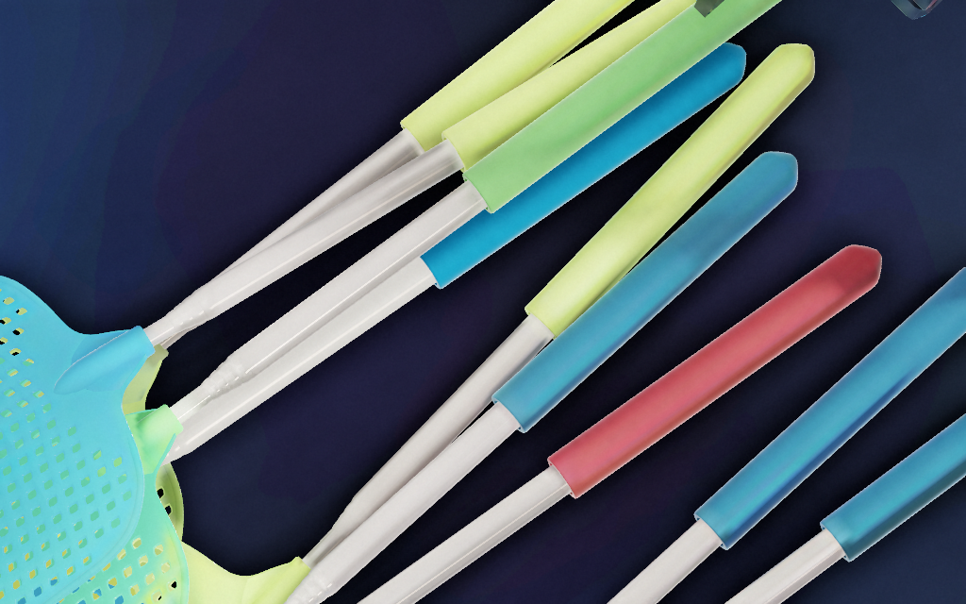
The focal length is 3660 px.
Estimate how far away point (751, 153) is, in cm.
89.9
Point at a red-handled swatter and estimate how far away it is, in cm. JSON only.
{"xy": [705, 377], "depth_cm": 87.6}
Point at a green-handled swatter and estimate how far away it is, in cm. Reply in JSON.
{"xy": [585, 111], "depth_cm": 87.5}
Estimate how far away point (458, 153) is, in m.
0.88
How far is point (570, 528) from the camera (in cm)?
88.4
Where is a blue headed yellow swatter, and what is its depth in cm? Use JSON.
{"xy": [60, 370], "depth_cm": 86.8}
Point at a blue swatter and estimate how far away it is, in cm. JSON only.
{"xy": [944, 321], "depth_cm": 87.9}
